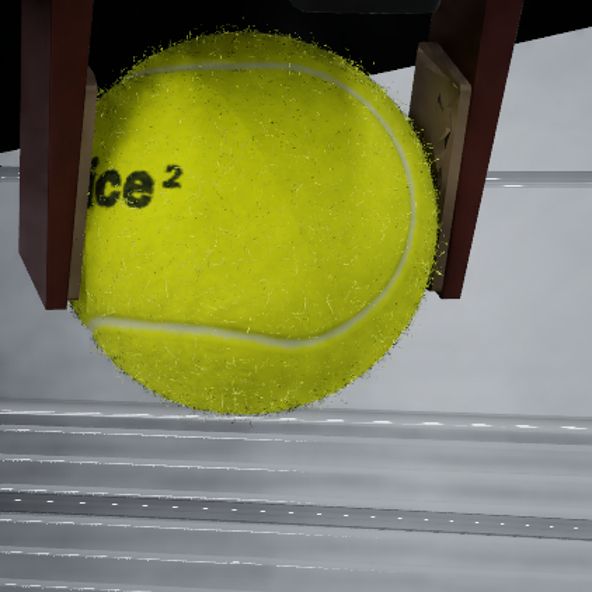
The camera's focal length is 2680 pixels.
Could you tell me the width of the yellow tennis ball at (250, 171)?
0.060 m
Estimate how far from the lens the yellow tennis ball at (250, 171) is.
0.430 m
